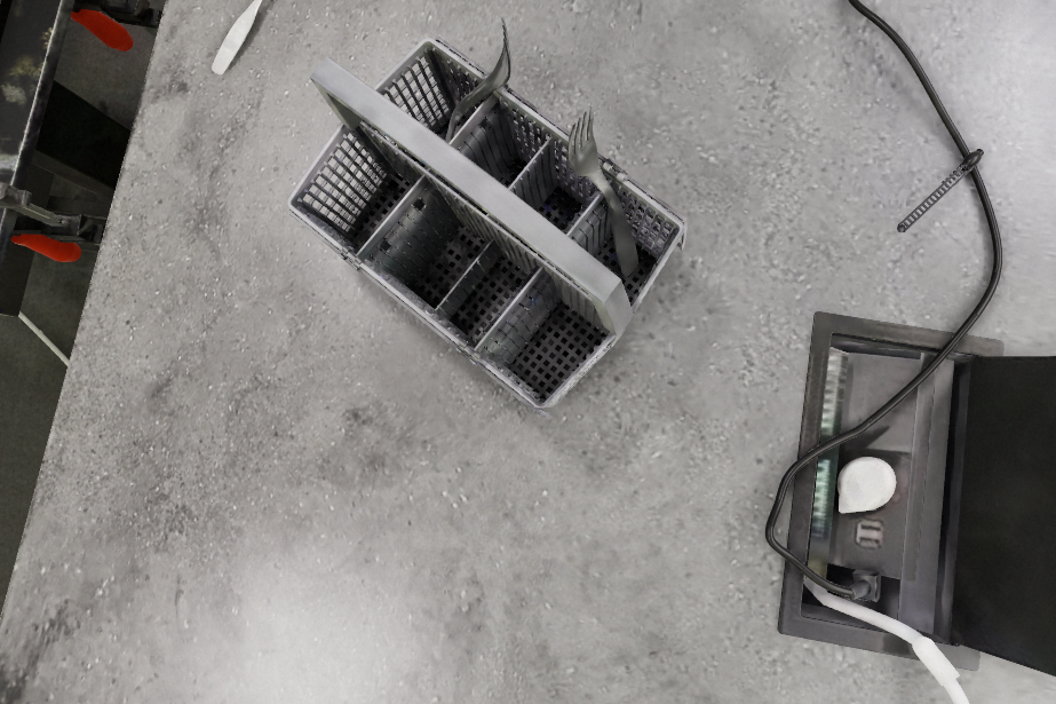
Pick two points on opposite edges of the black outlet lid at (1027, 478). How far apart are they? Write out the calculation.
Physical span ~ 19.9 cm
Opposite edges: (1018, 663), (1034, 356)
Apparent span = sqrt((1034 - 1018)**2 + (663 - 356)**2) = 307 px
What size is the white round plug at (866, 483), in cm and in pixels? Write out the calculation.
Physical span ~ 4.0 cm
Opposite edges: (837, 485), (895, 482)
Apparent span = sqrt((895 - 837)**2 + (485 - 482)**2) = 58 px
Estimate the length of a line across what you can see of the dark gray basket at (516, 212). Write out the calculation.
Physical span ~ 22.8 cm
Opposite edges: (310, 78), (625, 327)
Apparent span = sqrt((625 - 310)**2 + (327 - 78)**2) = 402 px
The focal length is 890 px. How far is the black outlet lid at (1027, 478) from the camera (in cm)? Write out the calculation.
Distance from the camera = focal length * physical span / apparent span = 890 * 19.9 / 307 = 57.7 cm
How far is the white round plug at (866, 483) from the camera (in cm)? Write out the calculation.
Distance from the camera = focal length * physical span / apparent span = 890 * 4.0 / 58 = 61.4 cm
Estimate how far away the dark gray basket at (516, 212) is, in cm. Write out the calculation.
Distance from the camera = focal length * physical span / apparent span = 890 * 22.8 / 402 = 50.5 cm
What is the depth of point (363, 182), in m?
0.659
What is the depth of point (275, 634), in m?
0.641
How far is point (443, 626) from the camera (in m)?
0.635
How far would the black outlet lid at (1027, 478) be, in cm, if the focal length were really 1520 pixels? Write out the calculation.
Distance from the camera = focal length * physical span / apparent span = 1520 * 19.9 / 307 = 98.5 cm
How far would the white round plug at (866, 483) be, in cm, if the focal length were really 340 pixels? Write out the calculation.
Distance from the camera = focal length * physical span / apparent span = 340 * 4.0 / 58 = 23.4 cm
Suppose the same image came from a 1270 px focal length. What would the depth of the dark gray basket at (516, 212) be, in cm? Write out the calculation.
Distance from the camera = focal length * physical span / apparent span = 1270 * 22.8 / 402 = 72.0 cm
